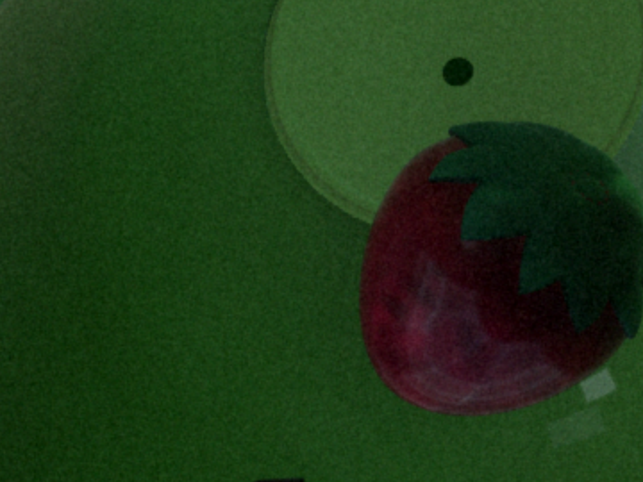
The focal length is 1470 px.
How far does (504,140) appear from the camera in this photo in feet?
0.760

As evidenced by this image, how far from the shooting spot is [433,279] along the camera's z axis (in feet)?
0.731

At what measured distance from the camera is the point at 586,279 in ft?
0.725

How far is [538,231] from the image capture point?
220mm

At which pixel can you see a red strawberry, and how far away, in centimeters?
[449, 325], 22.3 centimeters

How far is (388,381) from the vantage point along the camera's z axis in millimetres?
239

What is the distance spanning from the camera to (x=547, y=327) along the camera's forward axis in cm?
22.0

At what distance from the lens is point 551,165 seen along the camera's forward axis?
0.227 m

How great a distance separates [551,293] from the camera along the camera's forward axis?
0.220 metres
